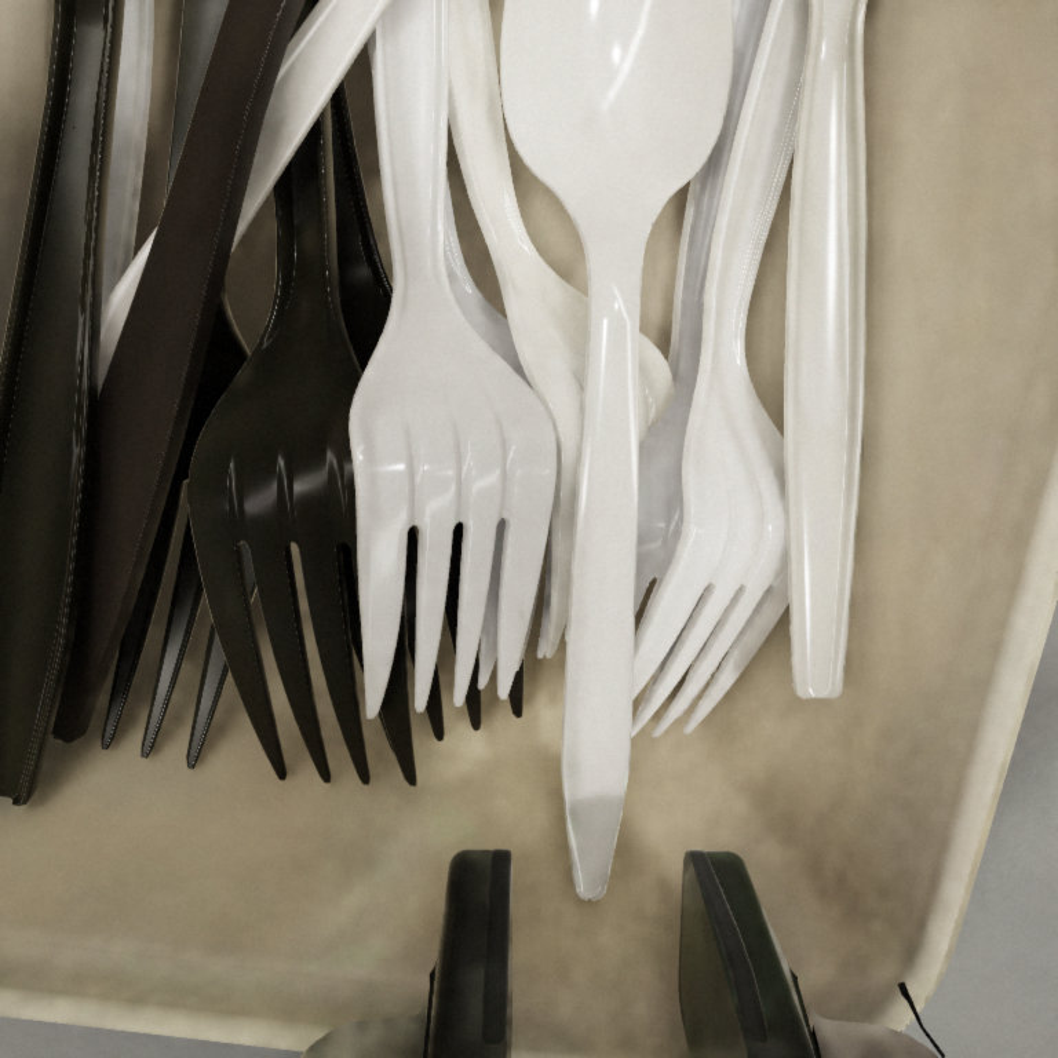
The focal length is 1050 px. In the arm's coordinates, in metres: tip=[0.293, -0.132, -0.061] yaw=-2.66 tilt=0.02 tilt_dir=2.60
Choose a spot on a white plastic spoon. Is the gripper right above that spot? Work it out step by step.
White plastic spoon: at (597, 87)
Spot straight below the gripper: (585, 840)
Offset right in the picture ≈ 0.002 m
Offset up in the picture ≈ 0.099 m
Picture right, in the arm's axes = (cos(yaw), sin(yaw)) = (cos(-2.66), sin(-2.66)) = (-0.886, -0.463)
Picture up, in the arm's axes = (-sin(yaw), cos(yaw)) = (0.463, -0.886)
Move = offset right × picture right + offset up × picture up = 0.002 × (-0.886, -0.463) + 0.099 × (0.463, -0.886) = (0.044, -0.089) m
Goal = tip + move = (0.293, -0.132) + (0.044, -0.089) = (0.337, -0.221) m
Length of the move = √(0.044² + (-0.089)²) = 0.099 m
Lined up (within 0.02 m)? 0.099 ≥ 0.02, so no
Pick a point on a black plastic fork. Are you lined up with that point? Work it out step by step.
Black plastic fork: at (194, 280)
Spot straight below the gripper: (585, 840)
Offset right in the picture ≈ -0.048 m
Offset up in the picture ≈ 0.074 m
Picture right, in the arm's axes = (cos(yaw), sin(yaw)) = (cos(-2.66), sin(-2.66)) = (-0.886, -0.463)
Picture up, in the arm's axes = (-sin(yaw), cos(yaw)) = (0.463, -0.886)
Move = offset right × picture right + offset up × picture up = -0.048 × (-0.886, -0.463) + 0.074 × (0.463, -0.886) = (0.077, -0.043) m
Goal = tip + move = (0.293, -0.132) + (0.077, -0.043) = (0.370, -0.175) m
Length of the move = √(0.077² + (-0.043)²) = 0.088 m
Lined up (within 0.02 m)? 0.088 ≥ 0.02, so no
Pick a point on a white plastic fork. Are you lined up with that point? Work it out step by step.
White plastic fork: at (424, 375)
Spot straight below the gripper: (585, 840)
Offset right in the picture ≈ -0.020 m
Offset up in the picture ≈ 0.063 m
Picture right, in the arm's axes = (cos(yaw), sin(yaw)) = (cos(-2.66), sin(-2.66)) = (-0.886, -0.463)
Picture up, in the arm's axes = (-sin(yaw), cos(yaw)) = (0.463, -0.886)
Move = offset right × picture right + offset up × picture up = -0.020 × (-0.886, -0.463) + 0.063 × (0.463, -0.886) = (0.047, -0.047) m
Goal = tip + move = (0.293, -0.132) + (0.047, -0.047) = (0.340, -0.179) m
Length of the move = √(0.047² + (-0.047)²) = 0.066 m
Lined up (within 0.02 m)? 0.066 ≥ 0.02, so no
